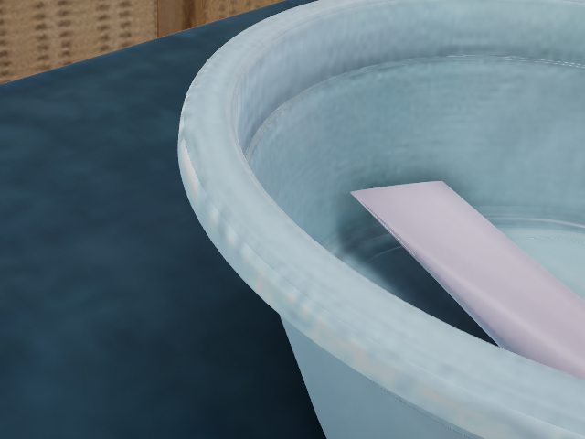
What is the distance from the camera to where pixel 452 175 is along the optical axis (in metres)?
0.35

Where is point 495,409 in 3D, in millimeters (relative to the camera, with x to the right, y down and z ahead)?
(35, 33, 142)

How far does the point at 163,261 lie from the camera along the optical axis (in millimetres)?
323

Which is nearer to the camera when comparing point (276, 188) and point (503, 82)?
point (276, 188)

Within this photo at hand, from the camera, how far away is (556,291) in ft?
0.89

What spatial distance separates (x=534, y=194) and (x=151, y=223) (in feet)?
0.54

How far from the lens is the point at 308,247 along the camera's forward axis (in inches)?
6.82

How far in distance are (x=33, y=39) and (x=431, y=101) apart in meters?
0.62

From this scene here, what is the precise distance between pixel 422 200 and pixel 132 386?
0.13 m

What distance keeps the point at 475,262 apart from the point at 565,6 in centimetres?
12.3

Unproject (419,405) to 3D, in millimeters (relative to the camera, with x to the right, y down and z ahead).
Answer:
(23, 34, 150)

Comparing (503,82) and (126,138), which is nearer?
(503,82)

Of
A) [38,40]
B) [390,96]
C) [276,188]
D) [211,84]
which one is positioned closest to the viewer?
[211,84]

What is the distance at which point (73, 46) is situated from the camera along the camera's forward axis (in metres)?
0.87

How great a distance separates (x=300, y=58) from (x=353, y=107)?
3.8 cm

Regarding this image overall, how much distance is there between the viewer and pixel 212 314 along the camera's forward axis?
0.30 metres

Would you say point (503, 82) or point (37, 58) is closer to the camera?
point (503, 82)

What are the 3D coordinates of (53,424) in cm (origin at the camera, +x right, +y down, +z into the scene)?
(-7.2, 6.2, 25.0)

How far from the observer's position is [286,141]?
290 millimetres

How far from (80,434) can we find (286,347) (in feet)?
0.25

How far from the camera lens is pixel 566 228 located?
1.173 feet

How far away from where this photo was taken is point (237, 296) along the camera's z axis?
12.11 inches

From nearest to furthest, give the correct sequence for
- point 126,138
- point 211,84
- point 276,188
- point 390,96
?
point 211,84 < point 276,188 < point 390,96 < point 126,138
